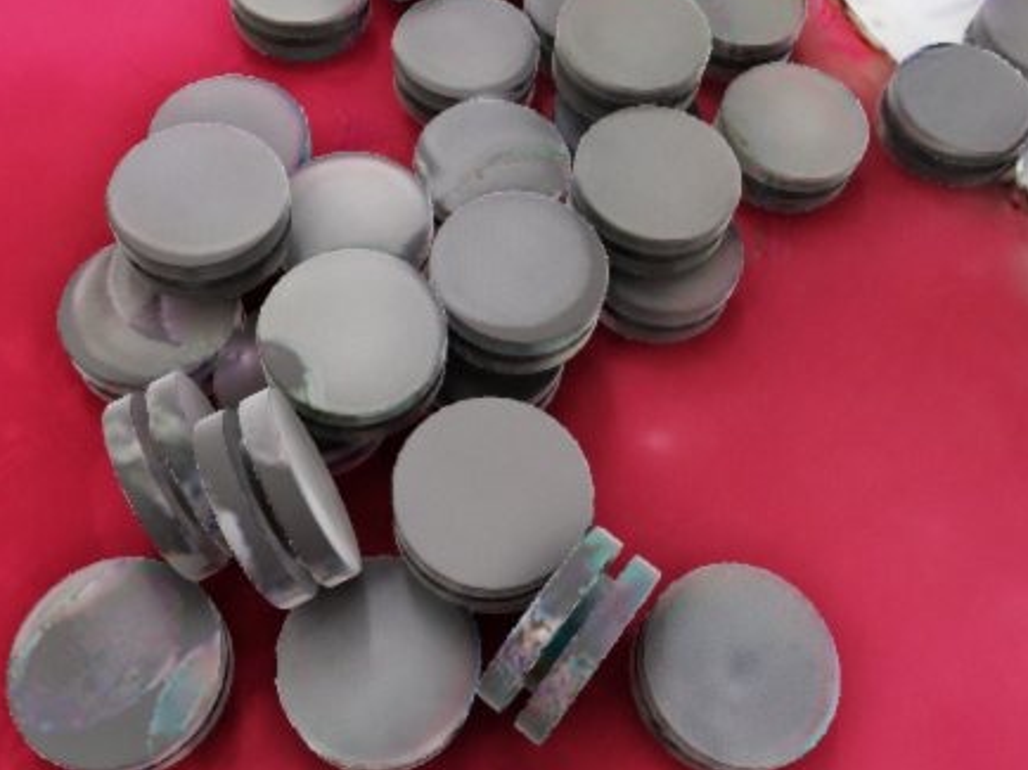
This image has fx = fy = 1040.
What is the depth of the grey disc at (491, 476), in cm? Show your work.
Real size: about 3.4 cm
Edge pixels: (491, 398), (491, 608)
Size in pixels = 608 - 398 = 210 px
Distance from the camera = focal length * real size / size in pixels = 1040 * 3.4 / 210 = 16.8 cm
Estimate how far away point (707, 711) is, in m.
0.17
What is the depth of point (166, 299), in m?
0.20
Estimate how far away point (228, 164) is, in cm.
19.6
